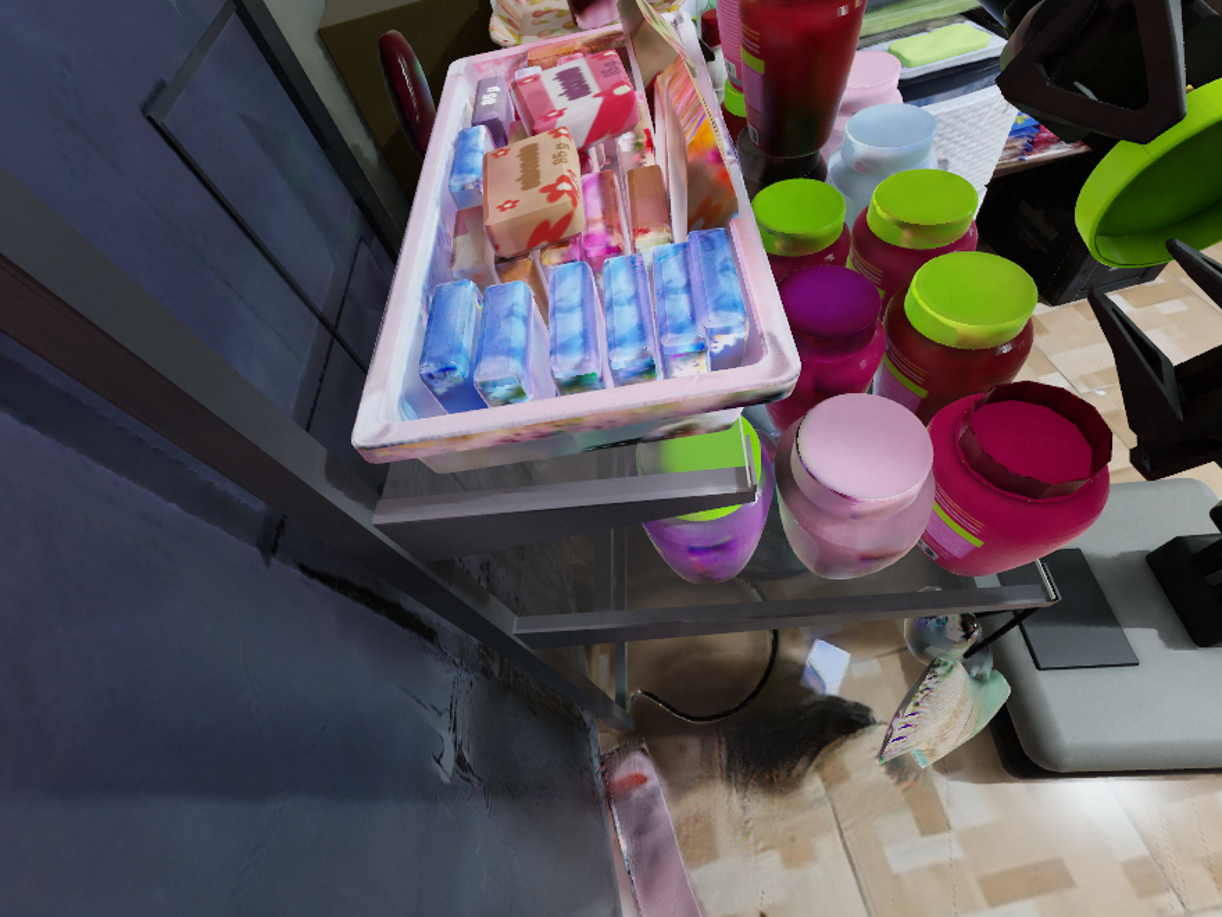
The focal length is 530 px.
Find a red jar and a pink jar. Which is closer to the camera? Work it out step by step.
Red jar: pixel (801, 113), depth ≈ 48.1 cm
Pink jar: pixel (1003, 498), depth ≈ 34.0 cm
Comparison: 34.0 < 48.1
Answer: pink jar
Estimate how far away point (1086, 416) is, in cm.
34.5
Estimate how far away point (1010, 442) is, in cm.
35.7
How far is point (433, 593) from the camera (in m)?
0.373
